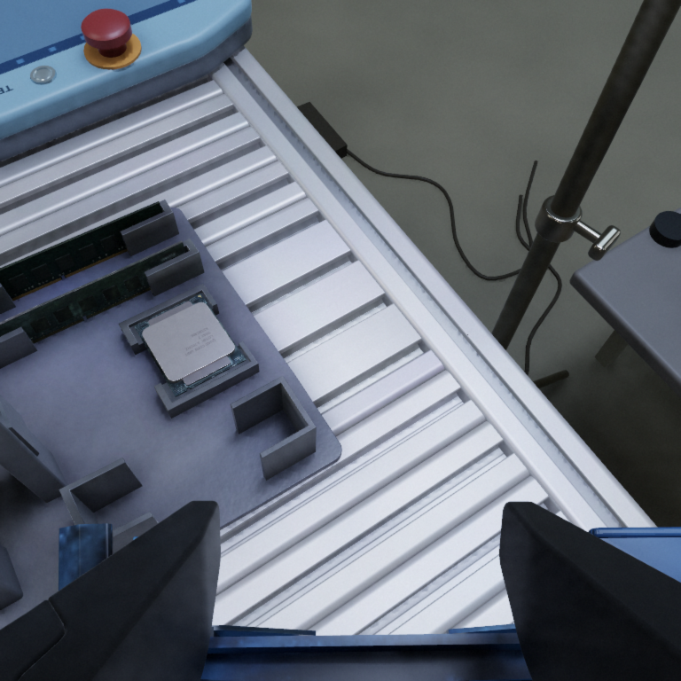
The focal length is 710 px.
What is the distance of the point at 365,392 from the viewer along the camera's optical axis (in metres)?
0.43

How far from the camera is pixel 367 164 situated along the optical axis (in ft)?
4.52

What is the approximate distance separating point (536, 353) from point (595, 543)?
45.11 inches

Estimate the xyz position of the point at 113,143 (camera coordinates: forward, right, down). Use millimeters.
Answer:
(516, -165, -143)

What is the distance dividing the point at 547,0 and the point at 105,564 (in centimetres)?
183.2

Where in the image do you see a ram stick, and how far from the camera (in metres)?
(112, 245), 0.451 metres

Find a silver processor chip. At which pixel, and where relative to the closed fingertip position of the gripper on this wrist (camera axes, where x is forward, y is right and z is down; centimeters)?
[195,339], offset (30.9, -9.0, -3.0)

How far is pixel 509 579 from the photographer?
104 millimetres

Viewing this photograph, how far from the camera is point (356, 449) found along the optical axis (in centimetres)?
40.9

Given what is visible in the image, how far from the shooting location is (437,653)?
0.12 metres

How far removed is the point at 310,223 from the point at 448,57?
3.924 feet

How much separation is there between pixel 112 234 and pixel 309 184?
0.461ft

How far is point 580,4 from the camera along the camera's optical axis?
164.1 cm

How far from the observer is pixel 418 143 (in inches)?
55.83

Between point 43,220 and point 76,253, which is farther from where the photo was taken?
point 43,220

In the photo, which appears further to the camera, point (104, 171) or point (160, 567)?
point (104, 171)

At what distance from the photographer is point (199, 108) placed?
1.755 feet

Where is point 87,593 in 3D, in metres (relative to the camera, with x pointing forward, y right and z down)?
(0.074, -0.026, 0.026)

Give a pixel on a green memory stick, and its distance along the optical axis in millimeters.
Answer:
(115, 283), 426 millimeters

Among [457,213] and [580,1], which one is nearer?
[457,213]
